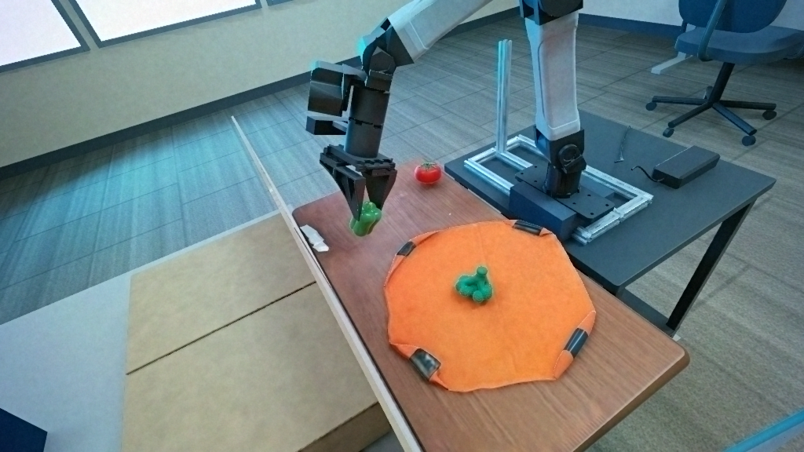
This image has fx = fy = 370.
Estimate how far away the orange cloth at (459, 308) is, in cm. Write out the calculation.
Real size ≈ 29.9 cm
Opposite edges: (388, 319), (586, 291)
Apparent size = √((586 − 388)² + (319 − 291)²) = 200 px
Depth = focal length × real size / apparent size = 370 × 29.9 / 200 = 55.3 cm
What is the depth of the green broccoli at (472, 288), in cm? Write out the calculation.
Real size ≈ 4.9 cm
Opposite edges: (460, 294), (489, 280)
Apparent size = √((489 − 460)² + (294 − 280)²) = 32 px
Depth = focal length × real size / apparent size = 370 × 4.9 / 32 = 56.7 cm
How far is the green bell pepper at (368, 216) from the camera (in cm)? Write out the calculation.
Real size ≈ 6.0 cm
Opposite edges: (354, 233), (376, 207)
Apparent size = √((376 − 354)² + (233 − 207)²) = 34 px
Depth = focal length × real size / apparent size = 370 × 6.0 / 34 = 65.3 cm
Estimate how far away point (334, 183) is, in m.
2.306
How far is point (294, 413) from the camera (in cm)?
48.5
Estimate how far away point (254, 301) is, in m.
0.644
